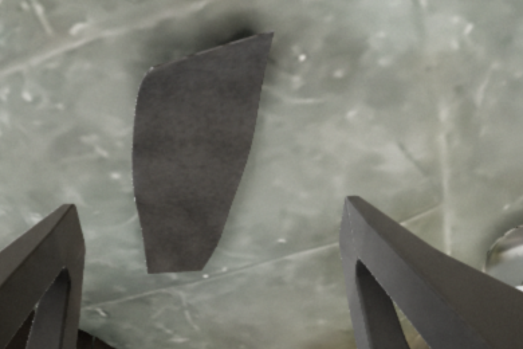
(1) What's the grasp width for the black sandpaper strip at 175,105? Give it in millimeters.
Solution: 40 millimeters
